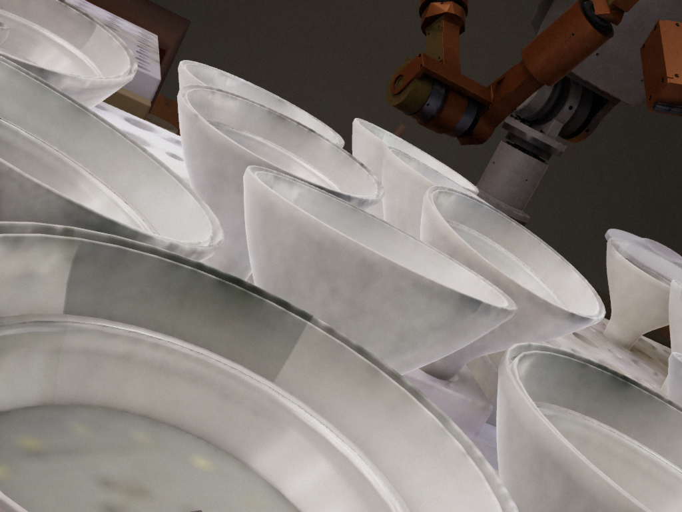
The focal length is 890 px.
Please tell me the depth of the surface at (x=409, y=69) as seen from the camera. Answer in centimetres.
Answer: approximately 109.6 cm
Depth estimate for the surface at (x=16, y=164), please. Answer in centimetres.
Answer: approximately 30.2 cm
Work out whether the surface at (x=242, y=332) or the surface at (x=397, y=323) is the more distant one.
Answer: the surface at (x=397, y=323)
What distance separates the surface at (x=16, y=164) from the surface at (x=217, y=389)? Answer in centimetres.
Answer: approximately 14.1 cm
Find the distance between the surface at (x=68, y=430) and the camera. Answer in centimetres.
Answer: approximately 18.0 cm
